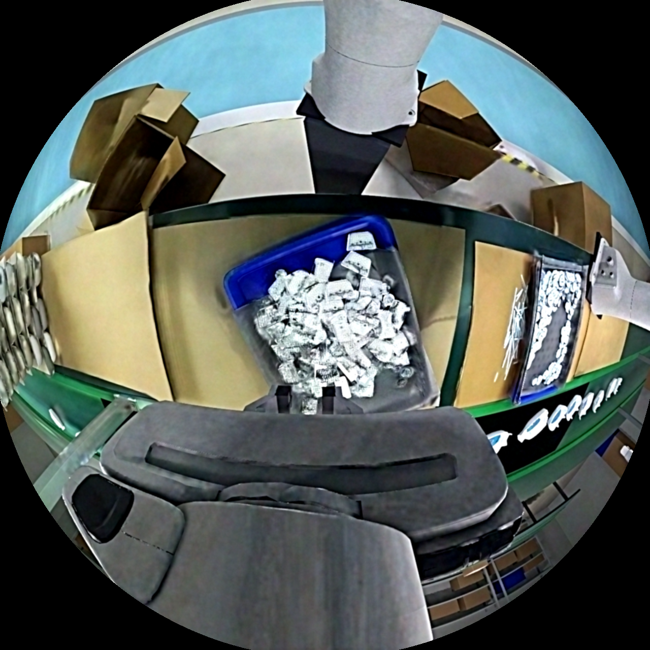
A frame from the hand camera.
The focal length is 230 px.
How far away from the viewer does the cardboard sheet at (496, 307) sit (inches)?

About 13.3 inches.

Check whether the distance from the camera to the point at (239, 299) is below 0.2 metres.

no

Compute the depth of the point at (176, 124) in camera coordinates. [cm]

Close to 64.8 centimetres.

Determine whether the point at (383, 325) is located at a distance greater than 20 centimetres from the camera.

yes

